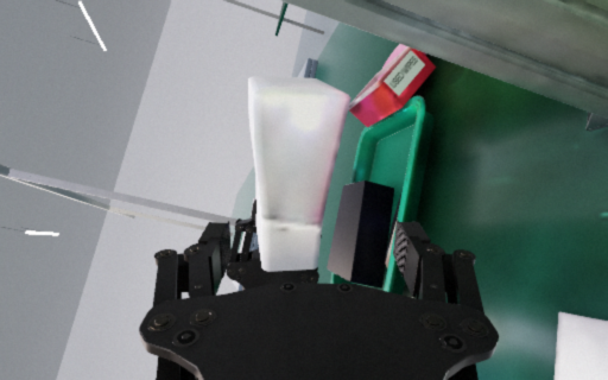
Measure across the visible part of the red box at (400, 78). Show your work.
Physical size ≈ 13.2 cm
Edges: (359, 120), (425, 55)
Apparent size = √((425 - 359)² + (120 - 55)²) = 93 px
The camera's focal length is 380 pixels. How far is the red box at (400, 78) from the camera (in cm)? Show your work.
Depth = focal length × physical size / apparent size = 380 × 13.2 / 93 = 53.9 cm
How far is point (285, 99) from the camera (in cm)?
26.2
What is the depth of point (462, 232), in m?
0.367
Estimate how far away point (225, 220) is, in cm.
209.0
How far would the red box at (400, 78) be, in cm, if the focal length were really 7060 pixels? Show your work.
Depth = focal length × physical size / apparent size = 7060 × 13.2 / 93 = 1002.1 cm
